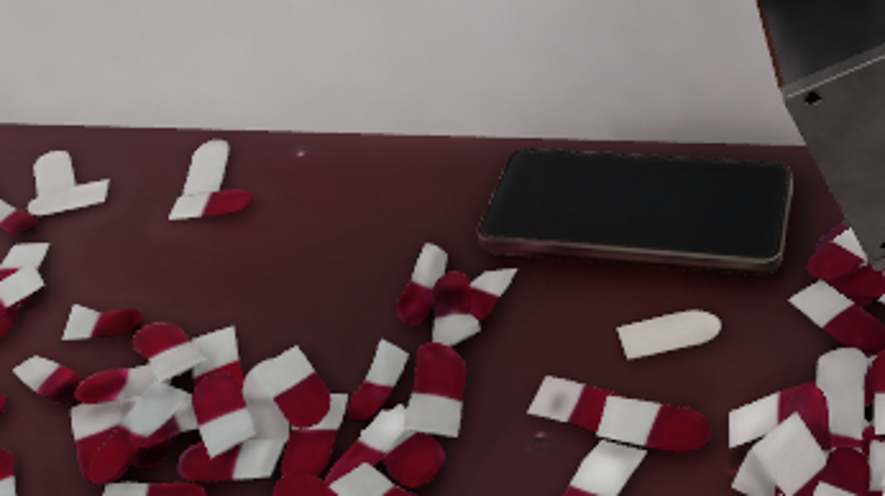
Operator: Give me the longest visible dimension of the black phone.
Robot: about 16.9 cm
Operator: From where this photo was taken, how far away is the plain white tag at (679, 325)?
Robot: about 58.3 cm
